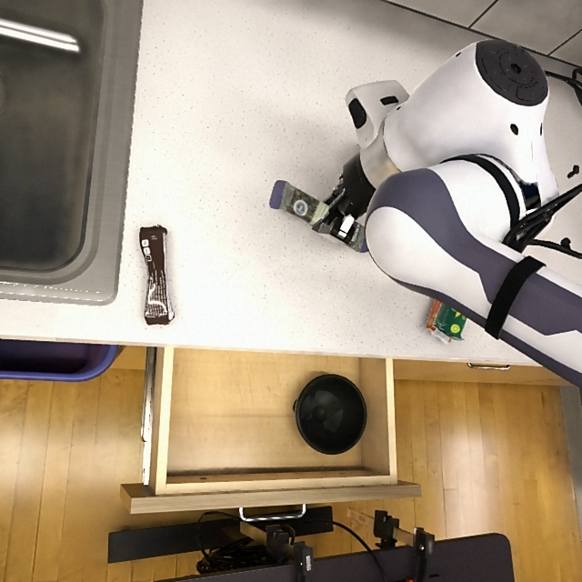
Does the point at (6, 27) lie beyond 170 cm of the camera?
[A] No
[B] Yes
A
Which of these two is further from the camera: the purple snack bar @ (296, 205), the black bowl @ (318, 414)?
[A] the black bowl
[B] the purple snack bar
A
How far away from the viewer does the point at (345, 237) sit?
[A] 43.2 cm
[B] 63.3 cm
B
Tell me the distance from the viewpoint to the brown snack bar @ (157, 241).
[A] 66.2 cm
[B] 291.1 cm
[C] 31.6 cm
[D] 138.8 cm
A
Distance from the black bowl @ (318, 414) to the brown snack bar @ (157, 241)?
[A] 40.5 cm
[B] 101.4 cm
[C] 64.0 cm
A
Estimate how far from the lens the point at (549, 497) is.
[A] 190.3 cm
[B] 414.4 cm
A
the point at (301, 174) or the point at (579, 578) nearer to camera
[A] the point at (301, 174)
[B] the point at (579, 578)
A
What is the true 3D distance from the point at (579, 578) to the purple snack bar @ (296, 205)?
[A] 338.0 cm
[B] 191.9 cm
B
